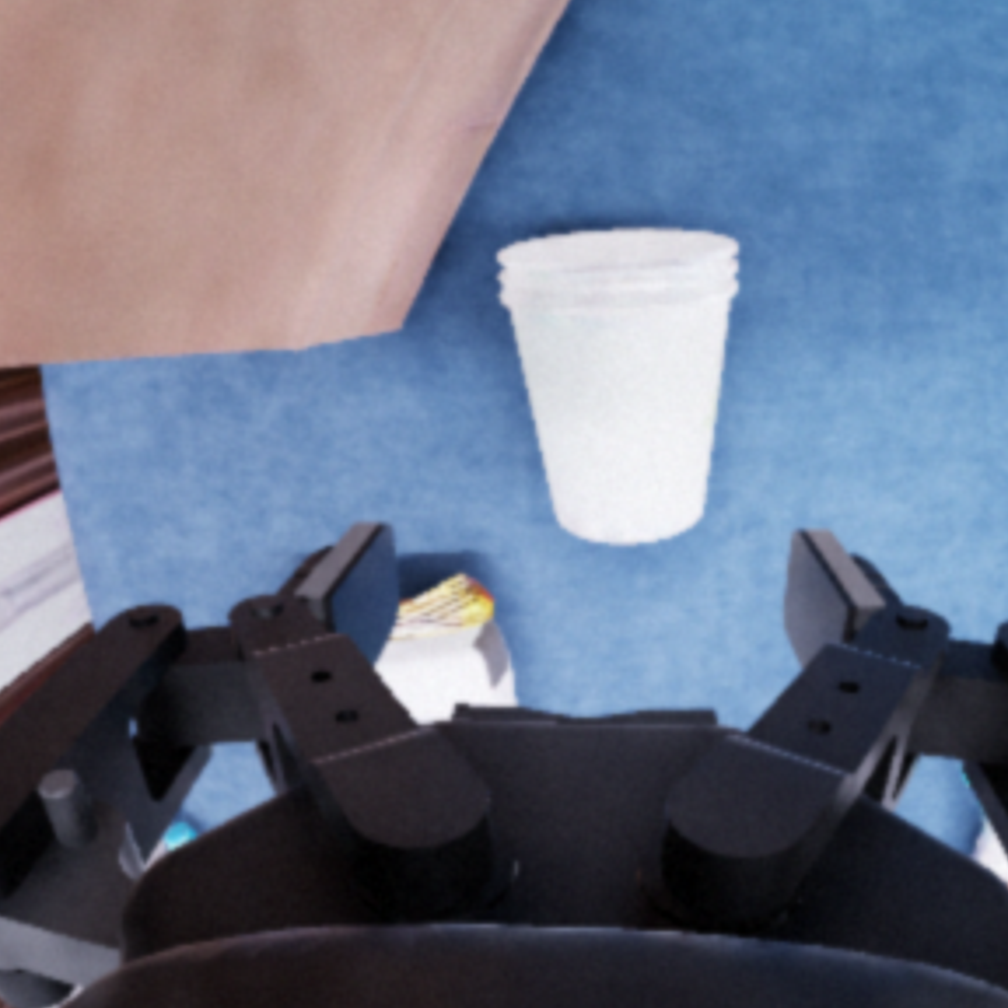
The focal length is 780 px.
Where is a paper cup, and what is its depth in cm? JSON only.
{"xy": [607, 267], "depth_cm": 20.7}
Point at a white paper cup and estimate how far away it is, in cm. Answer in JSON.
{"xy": [645, 470], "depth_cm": 24.0}
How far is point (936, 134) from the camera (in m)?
0.26
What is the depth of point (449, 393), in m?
0.30
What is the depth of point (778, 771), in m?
0.06
